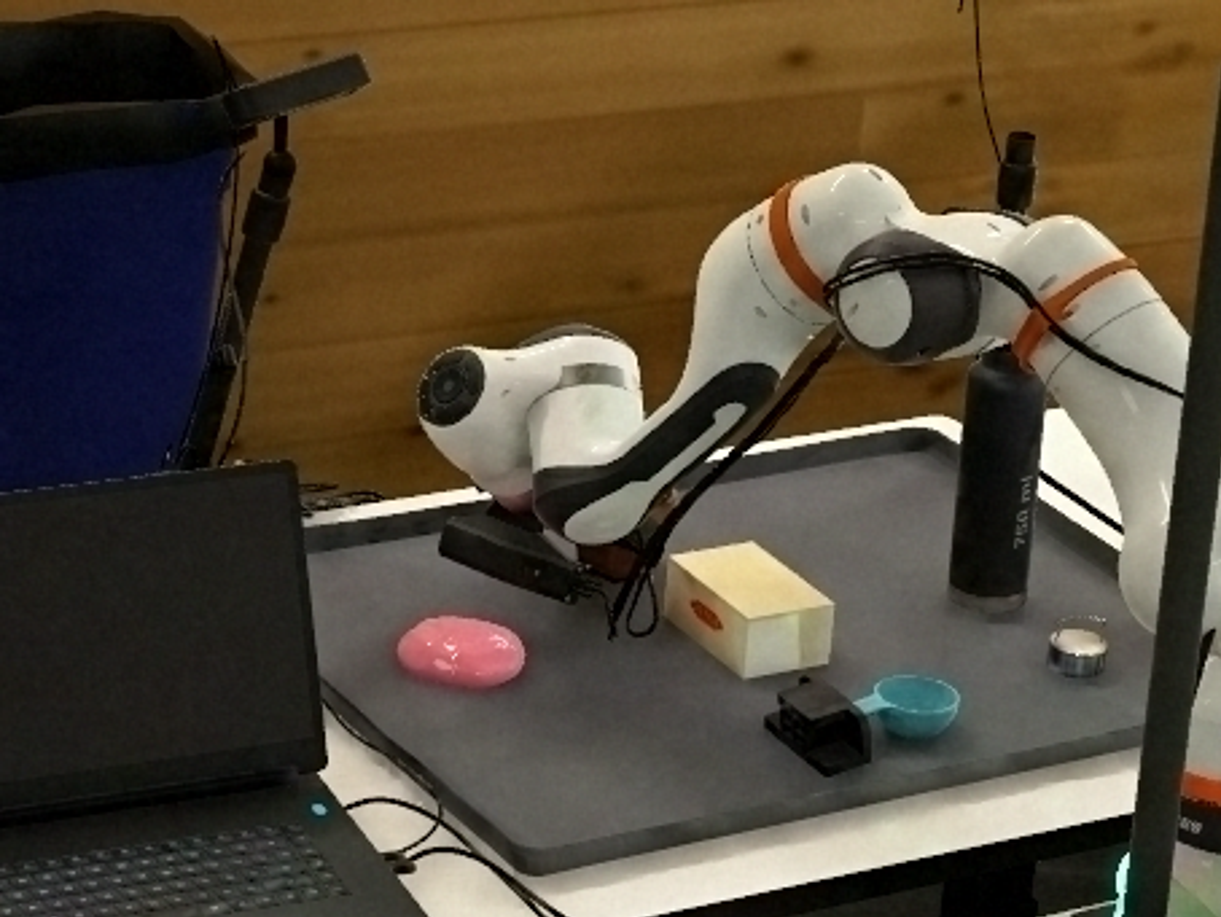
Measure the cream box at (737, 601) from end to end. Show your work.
Physical size: about 16.0 cm
Endpoints: (676, 554), (817, 664)
Size in pixels = sqrt((817 - 676)^2 + (664 - 554)^2) = 179 px
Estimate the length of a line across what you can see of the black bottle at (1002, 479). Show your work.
Physical size: about 7.1 cm
Endpoints: (957, 475), (1037, 483)
Size in pixels = sqrt((1037 - 957)^2 + (483 - 475)^2) = 80 px
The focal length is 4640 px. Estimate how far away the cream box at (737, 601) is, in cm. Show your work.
Depth = focal length * physical size / size in pixels = 4640 * 16.0 / 179 = 414.7 cm
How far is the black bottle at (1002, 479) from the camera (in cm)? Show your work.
Depth = focal length * physical size / size in pixels = 4640 * 7.1 / 80 = 411.8 cm
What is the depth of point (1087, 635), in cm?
405.7
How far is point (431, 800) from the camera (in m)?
3.72
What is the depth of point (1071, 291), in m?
3.51
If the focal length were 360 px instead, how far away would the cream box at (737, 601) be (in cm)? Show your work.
Depth = focal length * physical size / size in pixels = 360 * 16.0 / 179 = 32.2 cm
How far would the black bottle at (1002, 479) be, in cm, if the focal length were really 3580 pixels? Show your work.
Depth = focal length * physical size / size in pixels = 3580 * 7.1 / 80 = 317.7 cm
